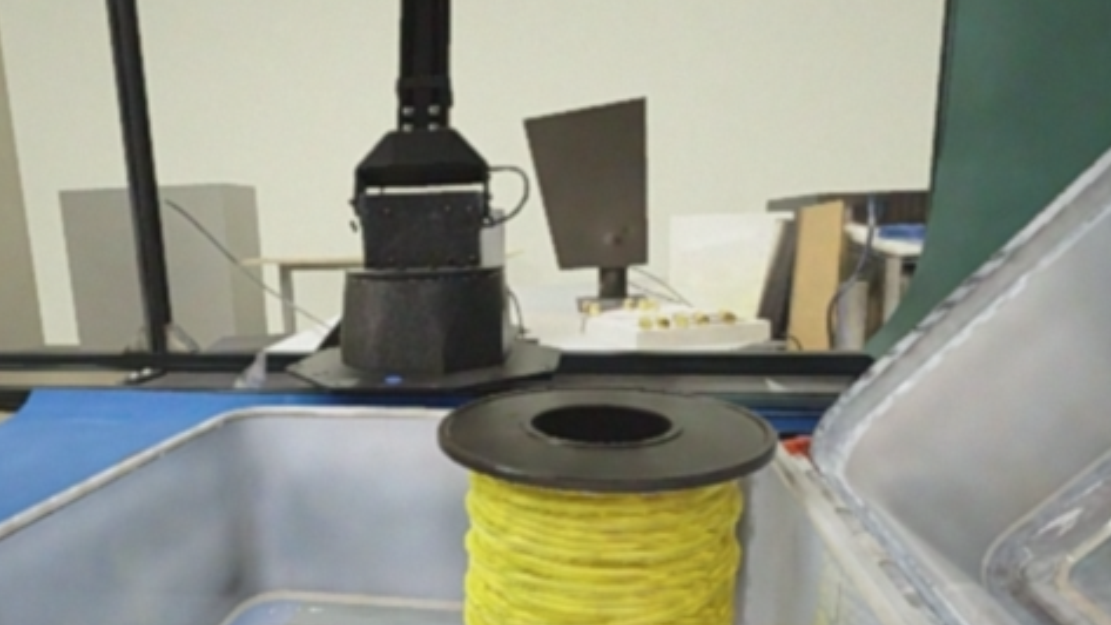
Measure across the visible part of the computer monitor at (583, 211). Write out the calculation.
Real size ≈ 18.7 cm
Endpoints: (547, 218), (648, 200)
Size in pixels = √((648 − 547)² + (218 − 200)²) = 103 px
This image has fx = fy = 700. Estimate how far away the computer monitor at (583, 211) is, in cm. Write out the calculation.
Distance = focal length × real size ÷ size in pixels = 700 × 18.7 ÷ 103 = 127.1 cm
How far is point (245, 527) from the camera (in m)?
0.239
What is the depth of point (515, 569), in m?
0.154
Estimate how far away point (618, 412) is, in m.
0.184
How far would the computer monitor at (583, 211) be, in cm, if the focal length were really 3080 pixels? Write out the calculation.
Distance = focal length × real size ÷ size in pixels = 3080 × 18.7 ÷ 103 = 559.2 cm
